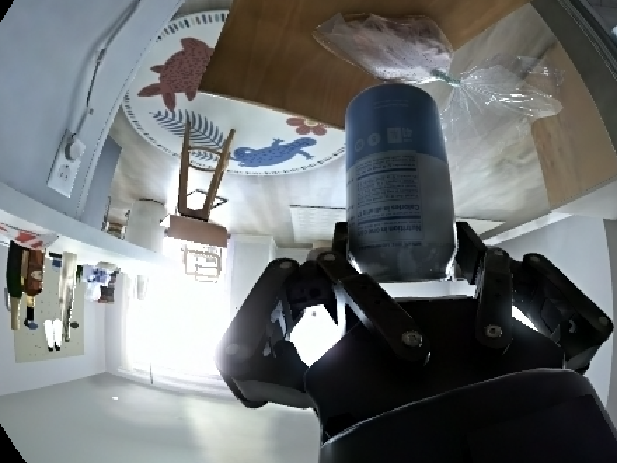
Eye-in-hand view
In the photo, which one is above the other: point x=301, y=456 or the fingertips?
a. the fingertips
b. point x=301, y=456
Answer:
a
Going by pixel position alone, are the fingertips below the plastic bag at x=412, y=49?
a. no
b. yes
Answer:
b
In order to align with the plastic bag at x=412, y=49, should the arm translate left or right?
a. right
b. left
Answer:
a
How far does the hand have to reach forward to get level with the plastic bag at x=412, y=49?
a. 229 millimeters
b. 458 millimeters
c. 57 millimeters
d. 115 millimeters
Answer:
a
